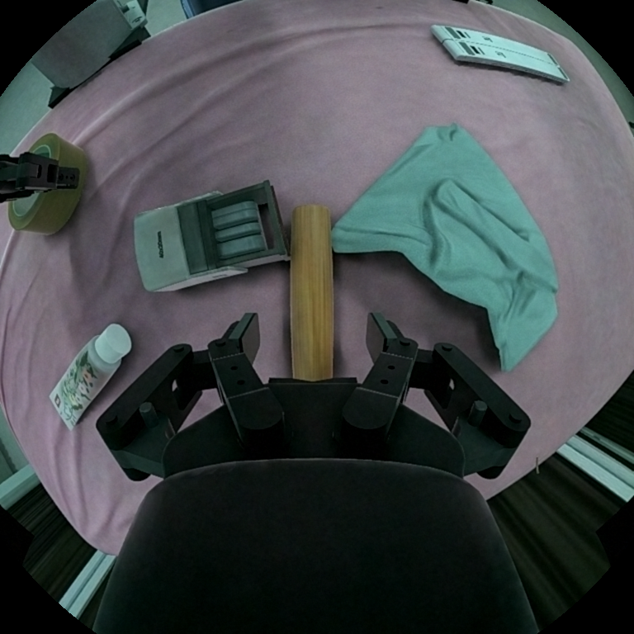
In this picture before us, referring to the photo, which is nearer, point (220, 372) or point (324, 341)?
point (220, 372)

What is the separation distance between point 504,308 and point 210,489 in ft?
0.672

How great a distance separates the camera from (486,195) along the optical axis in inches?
7.17

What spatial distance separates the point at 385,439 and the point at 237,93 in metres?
0.277

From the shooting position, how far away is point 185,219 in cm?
15.3

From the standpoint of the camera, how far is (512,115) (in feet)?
0.597

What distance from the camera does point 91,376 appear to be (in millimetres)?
169

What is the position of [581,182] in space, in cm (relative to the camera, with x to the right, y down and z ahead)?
(34.7, -17.6, 19.1)

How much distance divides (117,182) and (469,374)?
303 millimetres

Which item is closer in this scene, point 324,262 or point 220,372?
point 220,372

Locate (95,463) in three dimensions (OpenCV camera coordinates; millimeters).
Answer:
(-273, 180, 210)

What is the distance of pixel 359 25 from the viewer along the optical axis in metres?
0.166

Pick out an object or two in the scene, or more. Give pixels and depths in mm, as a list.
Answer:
- wooden rolling pin [309, 268]: 168 mm
- cloth [441, 210]: 178 mm
- long flat white slab [460, 54]: 158 mm
- white floral squeeze tube [73, 393]: 178 mm

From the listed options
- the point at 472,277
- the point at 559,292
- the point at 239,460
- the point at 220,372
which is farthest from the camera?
the point at 559,292

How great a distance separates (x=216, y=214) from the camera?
0.162 m

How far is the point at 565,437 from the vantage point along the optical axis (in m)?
0.225

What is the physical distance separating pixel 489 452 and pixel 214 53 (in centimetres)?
37.5

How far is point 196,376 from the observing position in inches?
4.16
